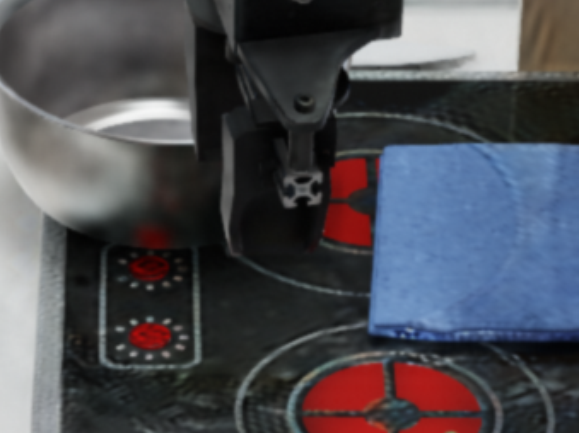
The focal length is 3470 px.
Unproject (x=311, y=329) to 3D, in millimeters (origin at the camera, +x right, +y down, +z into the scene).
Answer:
(7, 33, 1024)

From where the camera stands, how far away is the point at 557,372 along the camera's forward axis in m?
1.008

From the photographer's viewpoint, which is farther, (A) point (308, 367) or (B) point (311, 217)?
(A) point (308, 367)

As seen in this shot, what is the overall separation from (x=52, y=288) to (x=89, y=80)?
104mm

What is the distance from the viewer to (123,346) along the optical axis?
3.329 ft

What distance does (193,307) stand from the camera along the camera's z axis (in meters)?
1.033

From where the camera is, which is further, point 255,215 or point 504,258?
point 504,258

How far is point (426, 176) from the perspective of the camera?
42.85 inches

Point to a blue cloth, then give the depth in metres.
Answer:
[502,236], 1.060 metres

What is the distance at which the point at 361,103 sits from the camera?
44.69 inches

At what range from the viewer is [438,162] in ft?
3.594

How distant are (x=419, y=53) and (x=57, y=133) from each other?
17.5cm

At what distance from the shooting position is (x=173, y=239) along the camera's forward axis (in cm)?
104.5

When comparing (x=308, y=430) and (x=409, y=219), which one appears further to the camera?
(x=409, y=219)

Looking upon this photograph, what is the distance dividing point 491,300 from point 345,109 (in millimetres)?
125

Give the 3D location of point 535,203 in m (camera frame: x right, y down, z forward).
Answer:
(0.076, -0.004, 1.076)

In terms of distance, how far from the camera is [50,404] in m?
0.989

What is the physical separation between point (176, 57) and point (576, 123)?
0.431 ft
